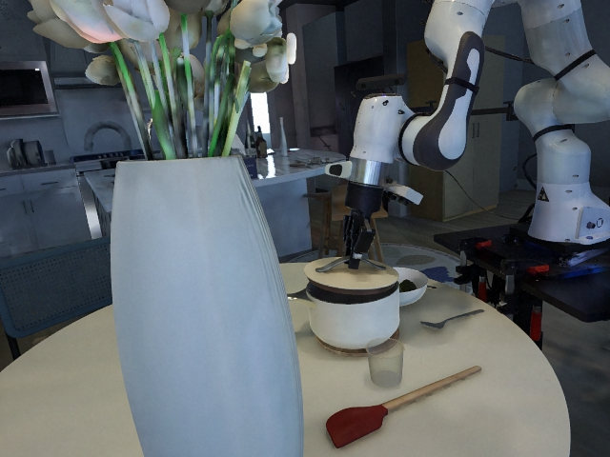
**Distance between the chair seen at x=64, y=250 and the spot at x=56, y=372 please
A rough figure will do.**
78 cm

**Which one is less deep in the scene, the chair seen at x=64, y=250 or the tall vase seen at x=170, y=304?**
the tall vase

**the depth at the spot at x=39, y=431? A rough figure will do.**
71 cm

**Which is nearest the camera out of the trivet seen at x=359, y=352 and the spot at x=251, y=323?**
the spot at x=251, y=323

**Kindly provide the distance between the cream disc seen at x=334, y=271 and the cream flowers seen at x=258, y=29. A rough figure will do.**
61 cm

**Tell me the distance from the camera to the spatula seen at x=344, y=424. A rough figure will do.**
64 cm

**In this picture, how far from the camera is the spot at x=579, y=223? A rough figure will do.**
99 cm

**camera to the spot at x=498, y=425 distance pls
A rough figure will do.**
64 cm

